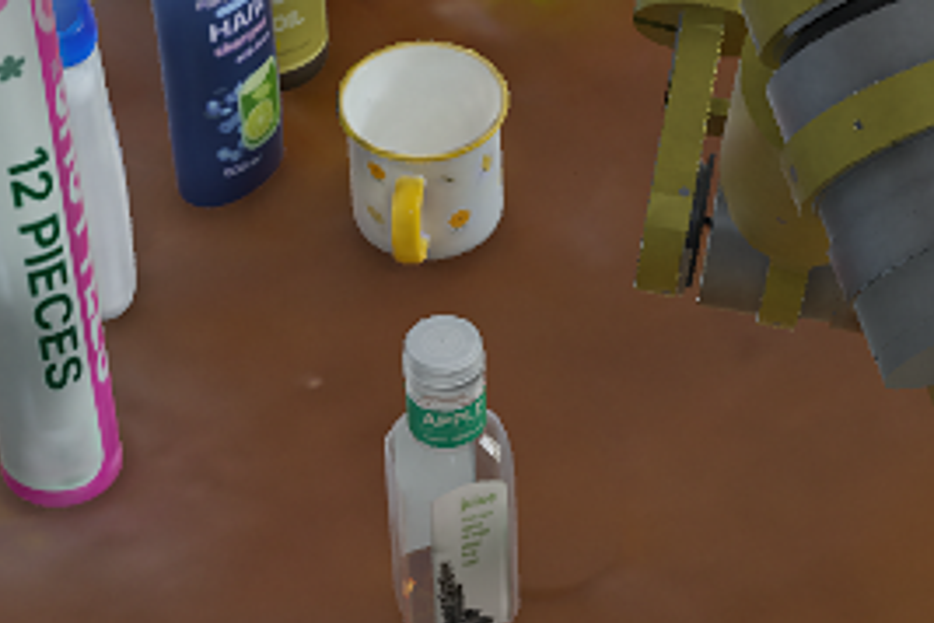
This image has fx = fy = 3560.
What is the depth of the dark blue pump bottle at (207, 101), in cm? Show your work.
Physical span ≈ 7.0 cm
Edges: (164, 106), (279, 94)
Span in the image = √((279 - 164)² + (106 - 94)²) = 116 px
Distance = focal length × physical span / span in the image = 3560 × 7.0 / 116 = 214.8 cm
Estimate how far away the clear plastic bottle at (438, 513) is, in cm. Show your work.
Physical span ≈ 6.9 cm
Edges: (389, 517), (517, 508)
Span in the image = √((517 - 389)² + (517 - 508)²) = 128 px
Distance = focal length × physical span / span in the image = 3560 × 6.9 / 128 = 191.9 cm
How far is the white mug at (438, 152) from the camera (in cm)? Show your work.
Physical span ≈ 8.7 cm
Edges: (350, 152), (499, 152)
Span in the image = 499 - 350 = 149 px
Distance = focal length × physical span / span in the image = 3560 × 8.7 / 149 = 207.9 cm
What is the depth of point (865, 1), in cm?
128.6
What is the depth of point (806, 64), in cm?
129.2
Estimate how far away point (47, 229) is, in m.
1.861
